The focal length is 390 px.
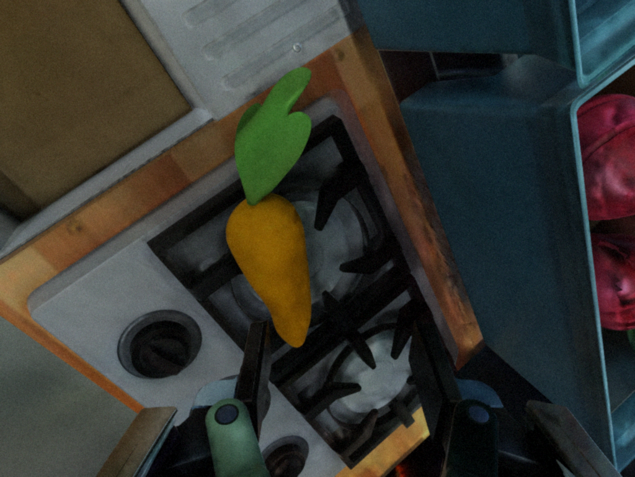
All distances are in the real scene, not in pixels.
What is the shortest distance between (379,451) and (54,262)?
35.4 centimetres

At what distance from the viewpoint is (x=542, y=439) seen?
104 mm

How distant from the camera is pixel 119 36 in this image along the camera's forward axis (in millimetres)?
282

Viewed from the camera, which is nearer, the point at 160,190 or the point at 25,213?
the point at 160,190

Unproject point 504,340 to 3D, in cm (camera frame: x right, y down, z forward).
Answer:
(14.3, 7.8, 30.2)

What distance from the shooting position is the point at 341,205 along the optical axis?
275 mm

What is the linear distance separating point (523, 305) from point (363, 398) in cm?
16.2

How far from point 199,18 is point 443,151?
15.2 cm

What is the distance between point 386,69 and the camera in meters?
0.27

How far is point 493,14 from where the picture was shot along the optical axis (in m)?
0.14

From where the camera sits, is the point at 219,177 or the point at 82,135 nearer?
the point at 219,177

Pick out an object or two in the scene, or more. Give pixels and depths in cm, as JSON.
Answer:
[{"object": "stove knob", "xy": [150, 348], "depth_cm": 23.0}, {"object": "orange toy vegetable", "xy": [262, 251], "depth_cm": 20.2}]

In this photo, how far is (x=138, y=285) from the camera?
23.2 cm

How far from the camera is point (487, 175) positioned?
193mm

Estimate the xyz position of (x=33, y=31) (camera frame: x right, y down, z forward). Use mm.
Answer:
(-183, -133, 255)

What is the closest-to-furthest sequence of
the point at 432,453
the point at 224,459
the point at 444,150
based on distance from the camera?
the point at 224,459 → the point at 444,150 → the point at 432,453

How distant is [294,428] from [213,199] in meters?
0.21

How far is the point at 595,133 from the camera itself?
15.4cm
